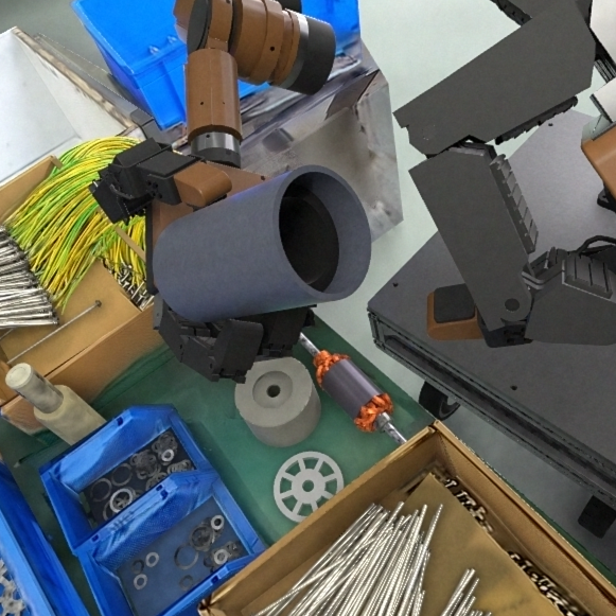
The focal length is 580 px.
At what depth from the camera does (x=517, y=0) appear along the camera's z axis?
7.25 inches

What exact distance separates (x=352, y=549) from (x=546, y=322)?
16.54 inches

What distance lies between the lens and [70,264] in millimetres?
773

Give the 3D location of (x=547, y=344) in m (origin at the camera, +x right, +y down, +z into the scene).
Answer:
(0.354, 0.053, 0.861)

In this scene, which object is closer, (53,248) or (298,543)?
(298,543)

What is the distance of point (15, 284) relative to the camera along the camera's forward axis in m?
0.778

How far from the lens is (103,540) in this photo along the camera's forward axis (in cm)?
55.8

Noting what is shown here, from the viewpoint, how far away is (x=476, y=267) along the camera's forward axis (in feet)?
0.522

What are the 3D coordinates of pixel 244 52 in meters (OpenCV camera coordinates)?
(-0.062, -0.251, 0.562)

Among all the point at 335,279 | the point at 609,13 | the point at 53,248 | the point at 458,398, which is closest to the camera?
the point at 609,13

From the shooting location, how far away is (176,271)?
349 millimetres

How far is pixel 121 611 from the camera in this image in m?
0.550

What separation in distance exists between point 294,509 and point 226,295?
1.147ft

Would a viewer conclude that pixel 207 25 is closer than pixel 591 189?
Yes

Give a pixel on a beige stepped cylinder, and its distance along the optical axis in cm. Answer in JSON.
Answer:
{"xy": [55, 406], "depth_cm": 62.8}

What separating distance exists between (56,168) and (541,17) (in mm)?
861

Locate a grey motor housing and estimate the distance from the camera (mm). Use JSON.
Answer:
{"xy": [245, 269], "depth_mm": 305}

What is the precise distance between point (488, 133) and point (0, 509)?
1.755 ft

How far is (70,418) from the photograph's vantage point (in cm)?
64.0
